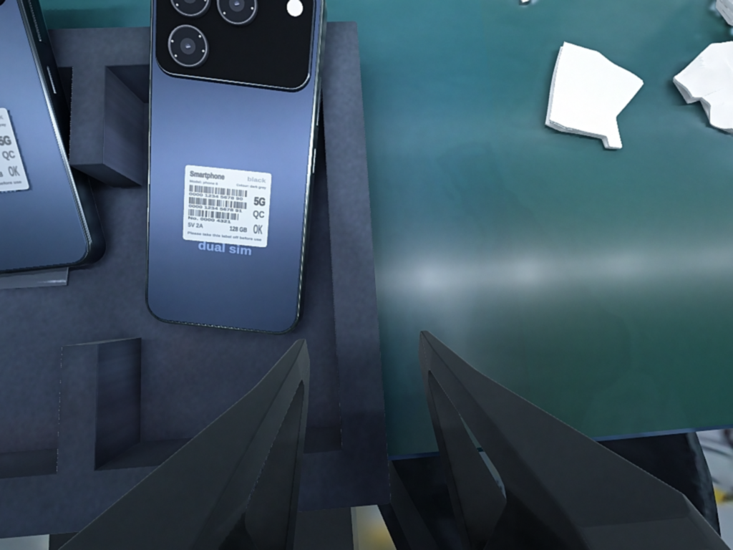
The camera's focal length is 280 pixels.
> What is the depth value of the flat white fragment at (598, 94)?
17.0 cm
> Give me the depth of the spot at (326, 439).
13.0 cm
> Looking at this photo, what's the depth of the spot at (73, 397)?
11.8 cm
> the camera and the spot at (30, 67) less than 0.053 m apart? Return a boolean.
false
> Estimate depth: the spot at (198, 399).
14.3 cm
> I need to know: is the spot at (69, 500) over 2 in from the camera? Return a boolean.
true
